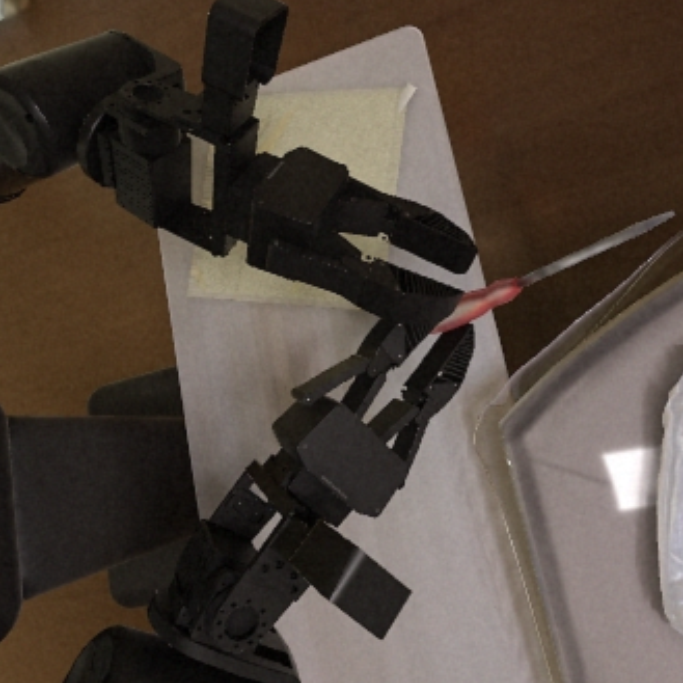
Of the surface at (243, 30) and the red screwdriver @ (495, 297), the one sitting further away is the red screwdriver @ (495, 297).
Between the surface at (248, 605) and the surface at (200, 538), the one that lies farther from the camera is the surface at (200, 538).
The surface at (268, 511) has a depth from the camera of 0.410 metres.
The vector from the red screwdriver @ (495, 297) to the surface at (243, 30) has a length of 0.221 metres.
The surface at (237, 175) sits 0.373 metres from the camera.
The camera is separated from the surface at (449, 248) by 0.394 metres.
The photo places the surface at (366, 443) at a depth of 0.357 metres.
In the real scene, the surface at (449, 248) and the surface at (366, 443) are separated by 0.151 metres, point to point.
